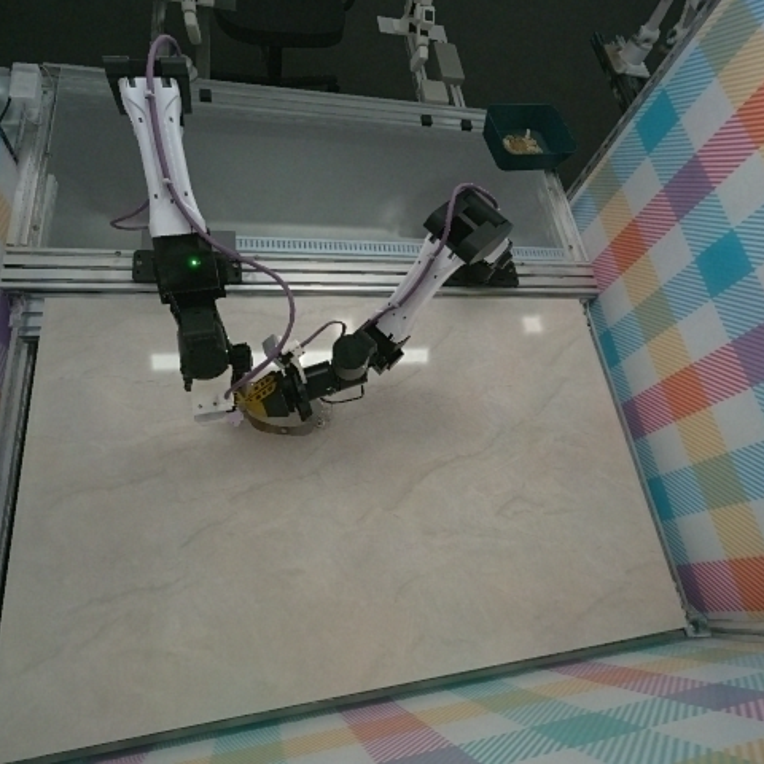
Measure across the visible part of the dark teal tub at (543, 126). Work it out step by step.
Physical size ≈ 23.3 cm
Opposite edges: (484, 137), (573, 137)
Apparent size = 573 - 484 = 89 px
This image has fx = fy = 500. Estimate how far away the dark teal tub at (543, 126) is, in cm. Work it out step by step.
Depth = focal length * physical size / apparent size = 500 * 23.3 / 89 = 130.9 cm
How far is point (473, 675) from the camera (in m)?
0.847
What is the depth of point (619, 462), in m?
1.021
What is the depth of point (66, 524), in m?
0.763
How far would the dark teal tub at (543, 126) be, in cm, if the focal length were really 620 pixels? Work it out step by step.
Depth = focal length * physical size / apparent size = 620 * 23.3 / 89 = 162.3 cm
